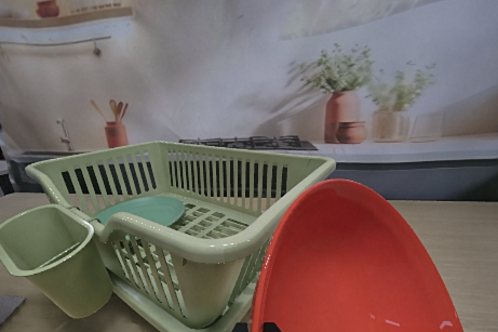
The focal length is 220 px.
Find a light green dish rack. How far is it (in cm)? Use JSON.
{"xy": [215, 254], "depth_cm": 13.8}
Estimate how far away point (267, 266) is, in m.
0.068
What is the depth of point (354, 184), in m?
0.118
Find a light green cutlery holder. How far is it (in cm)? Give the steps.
Position in the image: (52, 252)
Endpoints: (11, 216), (113, 287)
Size in the image = √((113 − 11)² + (287 − 216)²) = 124 px
True size ≈ 15.3 cm
Distance = focal length × true size / size in the image = 220 × 15.3 / 124 = 27.1 cm
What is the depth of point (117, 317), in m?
0.308
